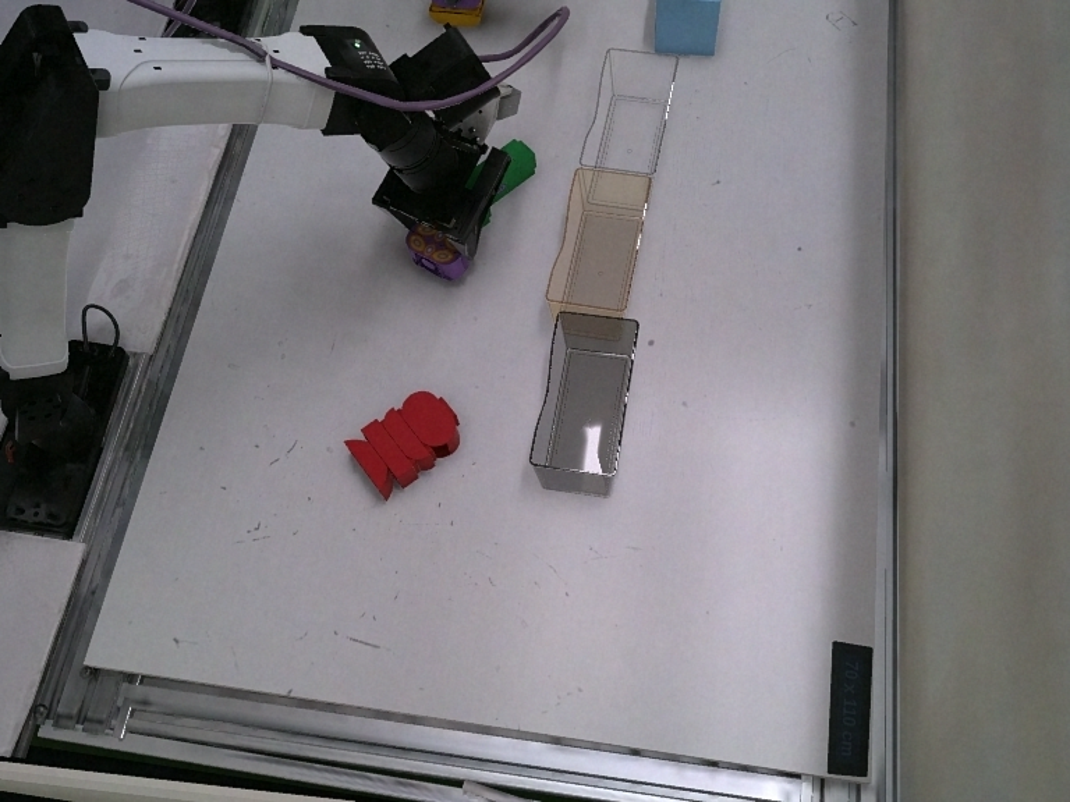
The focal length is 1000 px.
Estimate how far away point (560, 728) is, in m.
0.867
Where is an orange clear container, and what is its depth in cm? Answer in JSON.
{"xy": [610, 237], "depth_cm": 106.6}
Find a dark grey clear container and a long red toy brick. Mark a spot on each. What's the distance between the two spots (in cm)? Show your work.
Dark grey clear container: at (601, 389), depth ≈ 99.3 cm
Long red toy brick: at (406, 465), depth ≈ 94.4 cm
Difference across the image ≈ 20.1 cm
Depth difference = 99.3 − 94.4 = 4.9 cm
Straight-line distance = √(difference across the image² + depth difference²) = √(20.1² + 4.9²) = 20.7 cm
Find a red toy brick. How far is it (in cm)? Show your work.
Location: (443, 436)
Opposite edges: (412, 393), (455, 450)
Span in pixels = √((455 − 412)² + (450 − 393)²) = 71 px
Actual span ≈ 6.9 cm
Depth = focal length × actual span ÷ span in pixels = 1000 × 6.9 ÷ 71 = 97.2 cm
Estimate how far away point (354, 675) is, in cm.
89.9
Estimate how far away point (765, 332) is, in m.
1.010
